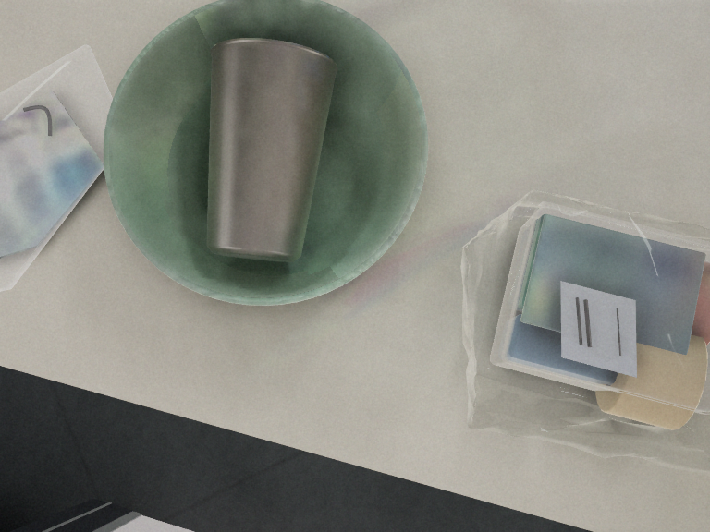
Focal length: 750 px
How much farther from the camera is pixel <176, 430> than pixel <618, 516>? I need it in mm. Format: JSON
Answer: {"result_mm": 766}
So how far away from us is pixel <662, 20> in this picture? I need it in mm. Format: JSON
Answer: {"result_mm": 384}
How far from the camera would you say the silver cup at <262, 177> is? I need it in mm. Format: JSON
Answer: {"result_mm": 311}
Which is closer: pixel <251, 131>, pixel <511, 94>? Format: JSON
Answer: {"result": "pixel <251, 131>"}
How far into the scene is pixel <221, 19>, counting from the camera? I need it in mm. Format: JSON
Answer: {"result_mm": 337}
Estimate the distance between the camera and pixel <358, 215>. I need it in mm. Format: JSON
Answer: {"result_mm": 356}
